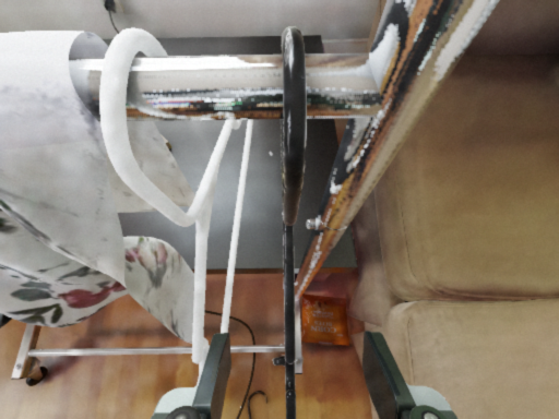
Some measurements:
Estimate the camera's range to the black clothes hanger seen at 294,172.
1) 6cm
2) 9cm
3) 15cm
4) 25cm
2
Depth estimate for point 11,359, please.
1) 18cm
2) 39cm
3) 8cm
4) 84cm
4
What distance separates point 203,155 from the camera?
1) 209cm
2) 401cm
3) 109cm
4) 57cm
4
how far is the black clothes hanger seen at 294,172 from the white clothes hanger seen at 110,95 in real life
1) 2cm
2) 6cm
3) 4cm
2
From point 203,155, how far is point 397,67?
1) 103cm
2) 53cm
2
Guess how far the white clothes hanger seen at 110,95 is from the lens.
1) 4cm
2) 1cm
3) 2cm
4) 8cm
4
